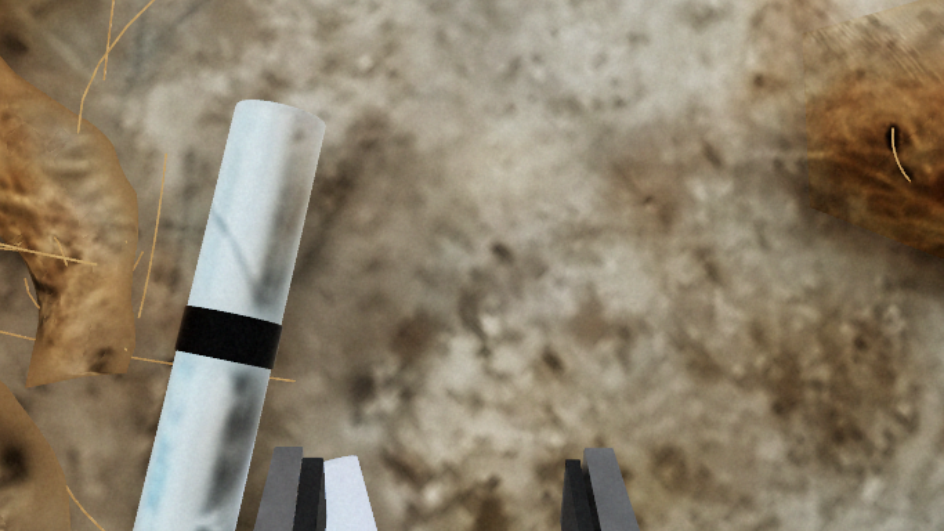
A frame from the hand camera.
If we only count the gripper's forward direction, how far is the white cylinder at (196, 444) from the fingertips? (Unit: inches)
1.4 in
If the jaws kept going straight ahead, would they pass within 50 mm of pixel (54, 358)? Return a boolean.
false
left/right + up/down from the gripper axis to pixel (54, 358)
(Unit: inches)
2.8 in left; 0.5 in down
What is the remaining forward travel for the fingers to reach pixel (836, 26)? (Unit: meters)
0.127 m
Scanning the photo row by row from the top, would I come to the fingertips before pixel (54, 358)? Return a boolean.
false
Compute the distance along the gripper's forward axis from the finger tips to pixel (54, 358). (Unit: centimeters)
4.6 cm
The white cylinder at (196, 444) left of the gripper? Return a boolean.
true
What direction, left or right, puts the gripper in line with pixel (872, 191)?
right
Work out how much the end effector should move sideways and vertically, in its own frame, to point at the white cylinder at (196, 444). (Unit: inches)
1.7 in left; 0.9 in down
